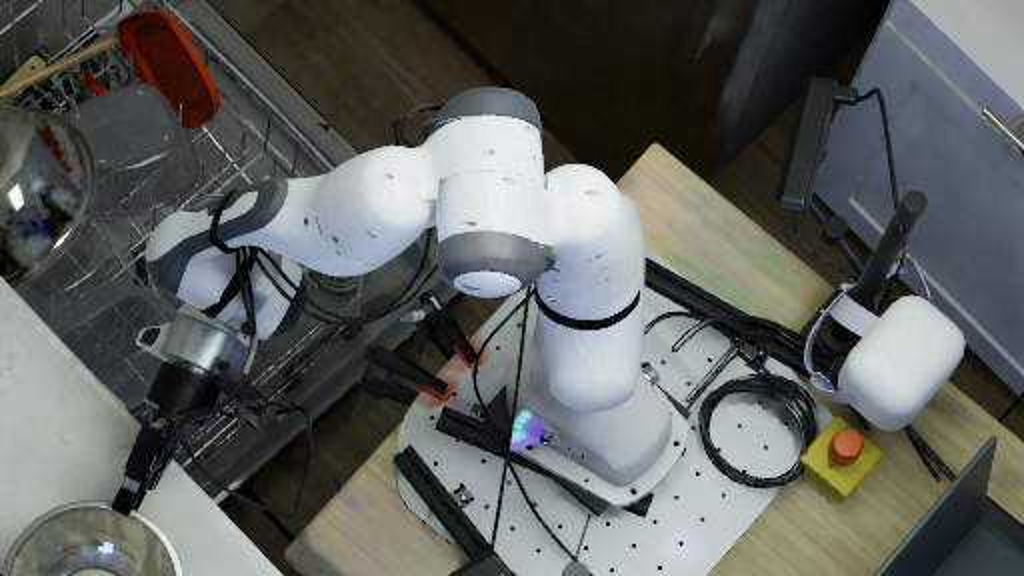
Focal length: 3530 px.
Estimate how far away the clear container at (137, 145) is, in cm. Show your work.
Physical size ≈ 12.9 cm
Edges: (94, 161), (189, 136)
Apparent size = √((189 - 94)² + (161 - 136)²) = 98 px
Distance = focal length × physical size / apparent size = 3530 × 12.9 / 98 = 464.7 cm
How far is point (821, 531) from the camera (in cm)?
421.1
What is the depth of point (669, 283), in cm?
427.1
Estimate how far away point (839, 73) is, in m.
5.280
